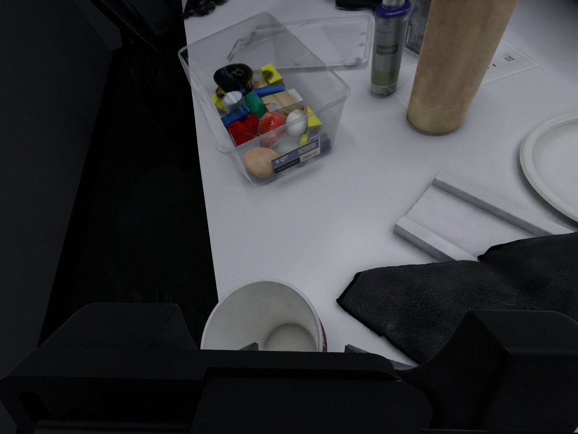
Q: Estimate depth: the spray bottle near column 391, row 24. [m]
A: 0.398 meters
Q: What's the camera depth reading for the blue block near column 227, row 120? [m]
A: 0.504 meters
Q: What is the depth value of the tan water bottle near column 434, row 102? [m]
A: 0.389 meters
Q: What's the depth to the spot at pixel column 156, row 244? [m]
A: 1.377 meters
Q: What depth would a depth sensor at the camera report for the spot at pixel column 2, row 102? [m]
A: 1.282 meters
